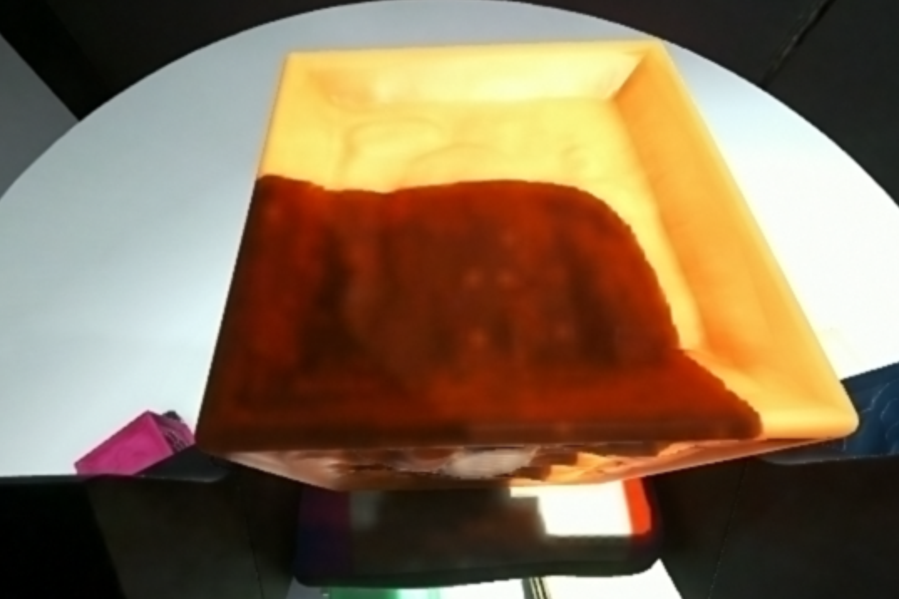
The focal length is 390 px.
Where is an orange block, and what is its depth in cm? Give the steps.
Position in the image: (561, 260)
Edges: (232, 274), (775, 257)
Size in the image = √((775 − 232)² + (274 − 257)²) = 543 px
Physical size ≈ 5.3 cm
Distance from the camera = focal length × physical size / size in the image = 390 × 5.3 / 543 = 3.8 cm
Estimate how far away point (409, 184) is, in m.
0.048
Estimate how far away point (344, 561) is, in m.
0.075
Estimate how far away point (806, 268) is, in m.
0.391
